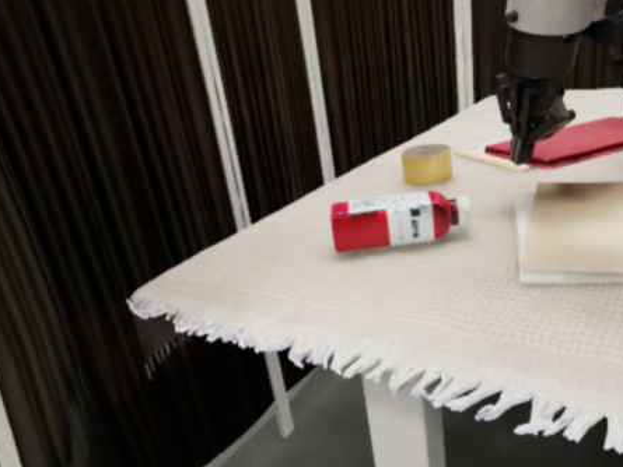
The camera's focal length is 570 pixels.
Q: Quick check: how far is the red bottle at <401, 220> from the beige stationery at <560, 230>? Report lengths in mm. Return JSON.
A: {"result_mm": 202}
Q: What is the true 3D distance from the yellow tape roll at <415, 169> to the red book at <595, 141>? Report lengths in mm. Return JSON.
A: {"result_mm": 325}
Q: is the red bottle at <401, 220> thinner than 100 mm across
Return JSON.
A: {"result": true}
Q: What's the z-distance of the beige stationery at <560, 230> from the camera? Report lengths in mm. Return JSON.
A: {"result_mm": 717}
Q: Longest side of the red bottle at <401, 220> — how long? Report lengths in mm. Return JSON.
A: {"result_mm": 169}
